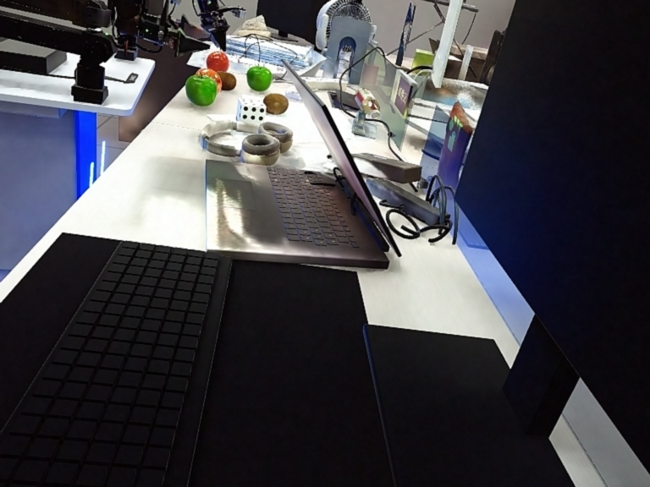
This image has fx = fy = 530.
**What depth does the camera see the grey headphones at (x=260, y=147) at?**
approximately 100.4 cm

**What depth does the camera see the laptop at (x=294, y=231) at?**
approximately 77.6 cm

**What depth does the camera see the spot at (x=486, y=83) at?**
approximately 265.6 cm

**What depth does the camera see the spot at (x=323, y=110) at?**
approximately 62.9 cm

**What depth does the camera see the spot at (x=291, y=377) at?**
approximately 51.8 cm

**What depth does the camera see the spot at (x=75, y=194) at?**
approximately 152.5 cm

**Let me know the depth of the spot at (x=32, y=281).**
approximately 57.8 cm

**Compute the depth of the spot at (x=13, y=400) in camera coordinates.**
approximately 43.2 cm

